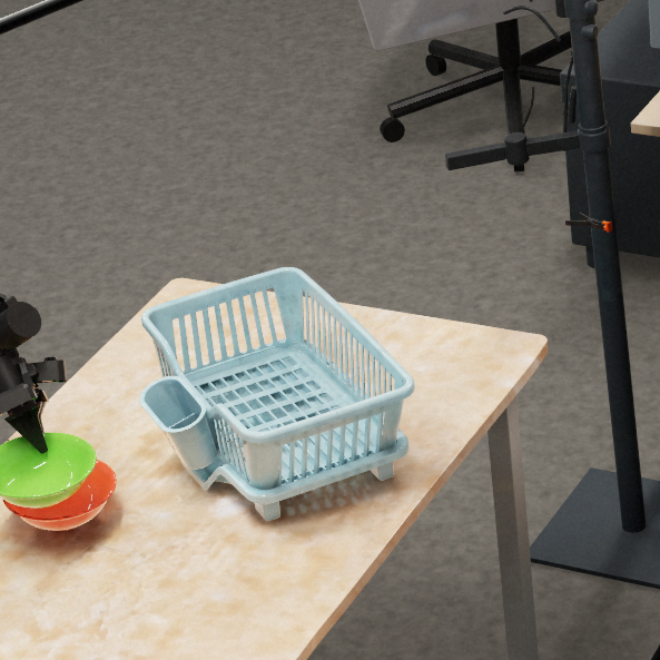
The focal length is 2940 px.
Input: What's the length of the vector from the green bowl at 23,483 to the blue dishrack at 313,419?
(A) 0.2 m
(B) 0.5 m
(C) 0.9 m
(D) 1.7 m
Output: B
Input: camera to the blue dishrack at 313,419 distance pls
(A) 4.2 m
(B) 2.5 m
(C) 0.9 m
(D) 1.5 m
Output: A
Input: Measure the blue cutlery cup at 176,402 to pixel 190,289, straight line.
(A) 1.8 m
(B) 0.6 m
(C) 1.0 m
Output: B
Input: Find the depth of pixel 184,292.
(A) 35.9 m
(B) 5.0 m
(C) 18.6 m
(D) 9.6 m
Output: B
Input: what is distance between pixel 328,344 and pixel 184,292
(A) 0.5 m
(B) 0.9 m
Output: A
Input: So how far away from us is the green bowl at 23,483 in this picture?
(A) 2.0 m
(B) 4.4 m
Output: B
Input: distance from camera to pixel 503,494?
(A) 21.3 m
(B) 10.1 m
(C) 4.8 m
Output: C
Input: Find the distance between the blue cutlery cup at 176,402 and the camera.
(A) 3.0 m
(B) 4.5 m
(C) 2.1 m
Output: B
